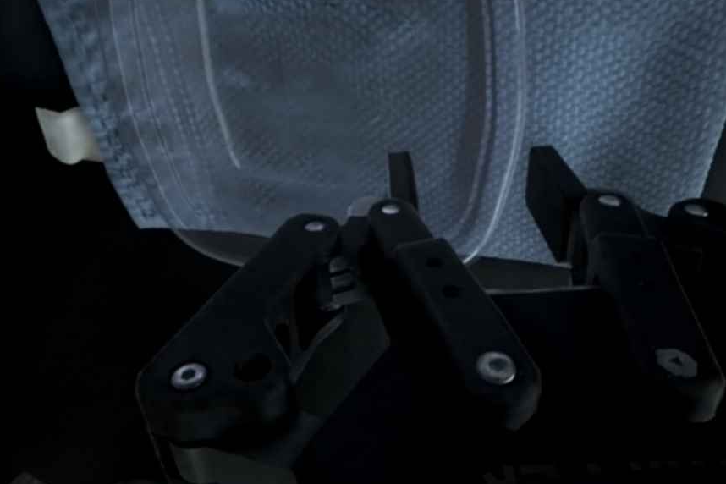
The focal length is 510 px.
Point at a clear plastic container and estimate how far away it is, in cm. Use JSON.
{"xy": [290, 117], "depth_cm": 27.2}
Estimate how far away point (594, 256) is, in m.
0.106
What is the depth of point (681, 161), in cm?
24.0
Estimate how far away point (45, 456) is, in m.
0.586
